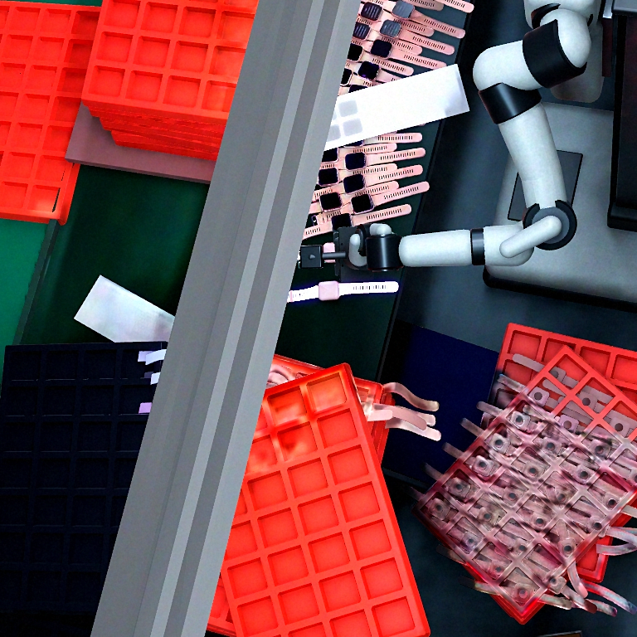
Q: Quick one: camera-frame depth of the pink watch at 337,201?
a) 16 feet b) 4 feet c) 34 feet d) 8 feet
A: d
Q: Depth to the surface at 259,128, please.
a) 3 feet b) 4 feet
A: a
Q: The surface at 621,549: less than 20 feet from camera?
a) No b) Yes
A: b
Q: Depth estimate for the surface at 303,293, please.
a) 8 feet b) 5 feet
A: a
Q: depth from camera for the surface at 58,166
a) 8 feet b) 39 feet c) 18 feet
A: a
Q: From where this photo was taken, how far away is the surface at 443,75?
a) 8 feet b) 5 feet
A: a
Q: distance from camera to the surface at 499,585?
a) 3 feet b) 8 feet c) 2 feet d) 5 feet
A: b
